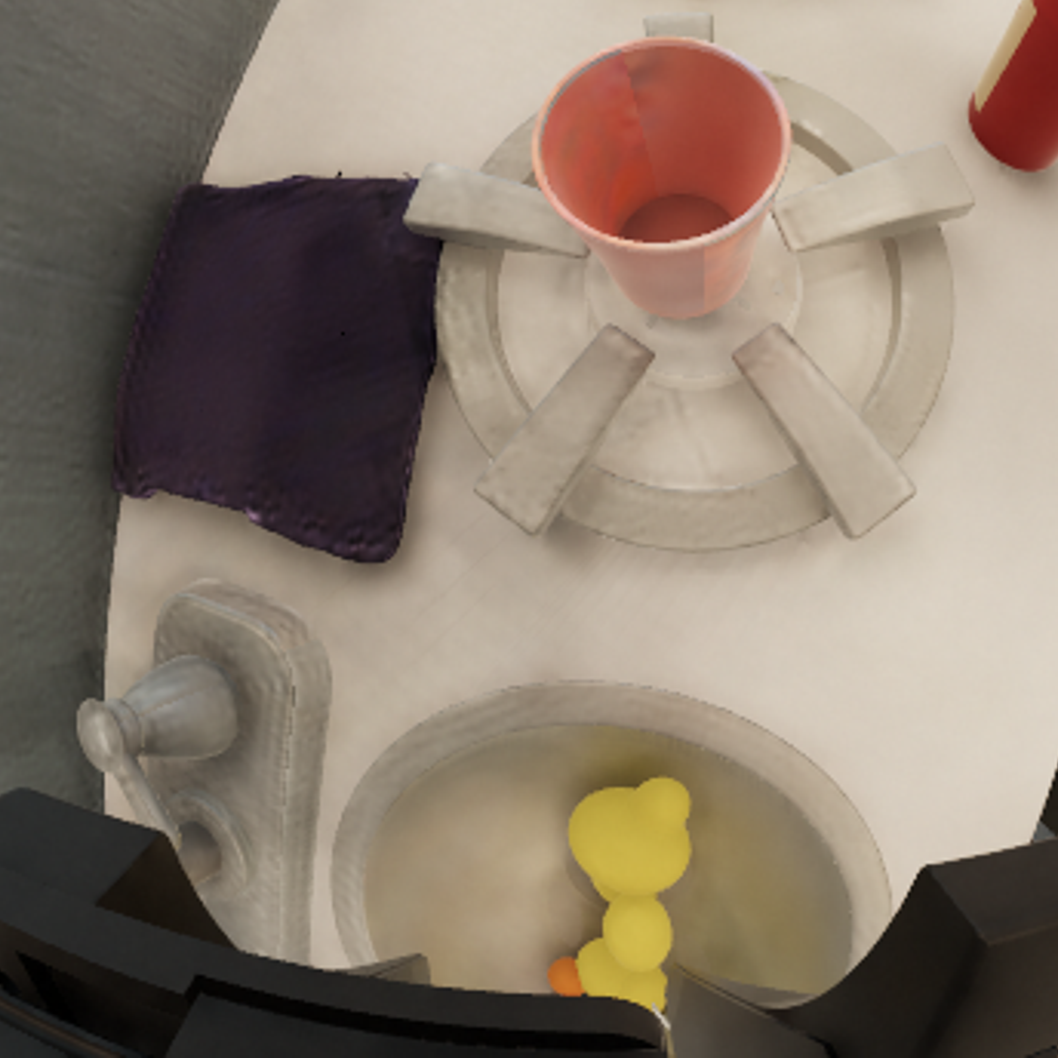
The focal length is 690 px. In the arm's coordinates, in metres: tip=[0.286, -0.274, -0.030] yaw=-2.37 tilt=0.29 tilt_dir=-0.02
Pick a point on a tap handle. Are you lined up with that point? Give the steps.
Tap handle: at (207, 715)
Going straight down, the gripper lands at: (592, 862)
Error right in the picture ≈ -0.093 m
Error up in the picture ≈ 0.049 m
Picture right, in the arm's axes = (cos(yaw), sin(yaw)) = (cos(-2.37), sin(-2.37)) = (-0.717, -0.697)
Picture up, in the arm's axes = (-sin(yaw), cos(yaw)) = (0.697, -0.717)
Move = error right × picture right + error up × picture up = -0.093 × (-0.717, -0.697) + 0.049 × (0.697, -0.717) = (0.101, 0.030) m
Goal = tip + move = (0.286, -0.274) + (0.101, 0.030) = (0.387, -0.244) m
Distance to move = √(0.101² + 0.030²) = 0.105 m
Lined up (within 0.02 m)? 0.105 ≥ 0.02, so no
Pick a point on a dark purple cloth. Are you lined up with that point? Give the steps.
Dark purple cloth: at (222, 361)
Going straight down, the gripper lands at: (592, 862)
Error right in the picture ≈ -0.110 m
Error up in the picture ≈ 0.145 m
Picture right, in the arm's axes = (cos(yaw), sin(yaw)) = (cos(-2.37), sin(-2.37)) = (-0.717, -0.697)
Picture up, in the arm's axes = (-sin(yaw), cos(yaw)) = (0.697, -0.717)
Move = error right × picture right + error up × picture up = -0.110 × (-0.717, -0.697) + 0.145 × (0.697, -0.717) = (0.180, -0.027) m
Goal = tip + move = (0.286, -0.274) + (0.180, -0.027) = (0.466, -0.301) m
Distance to move = √(0.180² + (-0.027)²) = 0.182 m
Lined up (within 0.02 m)? 0.182 ≥ 0.02, so no
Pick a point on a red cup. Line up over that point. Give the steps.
Red cup: at (656, 139)
Going straight down, the gripper lands at: (592, 862)
Error right in the picture ≈ 0.017 m
Error up in the picture ≈ 0.183 m
Picture right, in the arm's axes = (cos(yaw), sin(yaw)) = (cos(-2.37), sin(-2.37)) = (-0.717, -0.697)
Picture up, in the arm's axes = (-sin(yaw), cos(yaw)) = (0.697, -0.717)
Move = error right × picture right + error up × picture up = 0.017 × (-0.717, -0.697) + 0.183 × (0.697, -0.717) = (0.115, -0.143) m
Goal = tip + move = (0.286, -0.274) + (0.115, -0.143) = (0.401, -0.417) m
Distance to move = √(0.115² + (-0.143)²) = 0.184 m
Lined up before the move (within 0.02 m)? 0.184 ≥ 0.02, so no
